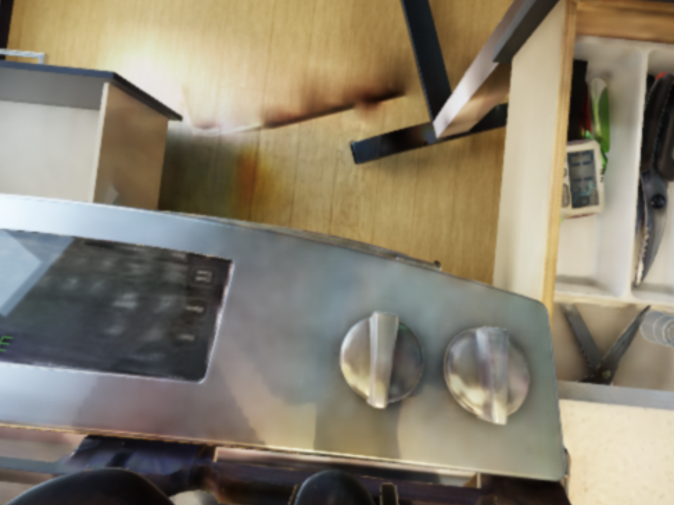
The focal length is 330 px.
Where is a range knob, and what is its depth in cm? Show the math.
Location: (365, 362)
Opposite edges: (351, 327), (413, 389)
Apparent size = √((413 − 351)² + (389 − 327)²) = 88 px
Real size ≈ 5.3 cm
Depth = focal length × real size ÷ apparent size = 330 × 5.3 ÷ 88 = 19.9 cm
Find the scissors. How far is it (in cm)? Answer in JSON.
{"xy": [664, 120], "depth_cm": 37.1}
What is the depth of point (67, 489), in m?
0.133
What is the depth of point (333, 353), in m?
0.222
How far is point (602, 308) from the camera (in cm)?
39.1
